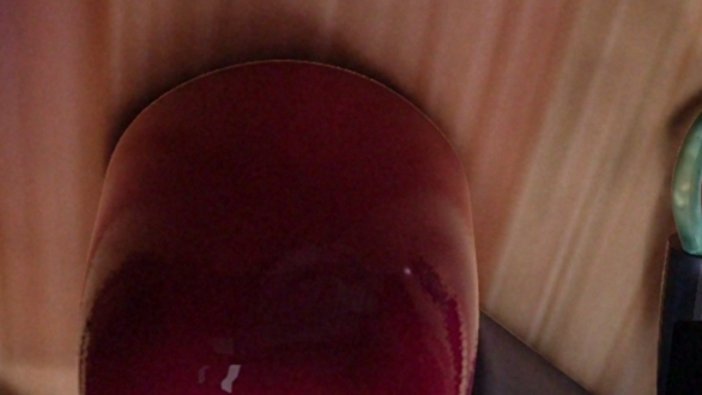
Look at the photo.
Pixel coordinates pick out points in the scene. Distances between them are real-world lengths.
- distance the spot at (37, 123) to the spot at (365, 150): 3.8 centimetres
- distance the spot at (262, 345) to the black cable seen at (695, 269): 5.1 centimetres
- distance the spot at (622, 207) to the spot at (693, 92): 1.6 centimetres
- distance the spot at (495, 30) to the spot at (525, 213): 2.4 centimetres
- camera depth of the black cable seen at (695, 269): 10.7 centimetres
- farther from viewpoint the spot at (622, 207) vs the spot at (365, 150): The spot at (622, 207)
- depth margin the spot at (37, 123) over the spot at (262, 345): 2.9 centimetres
- distance from camera to the spot at (693, 92): 10.6 centimetres
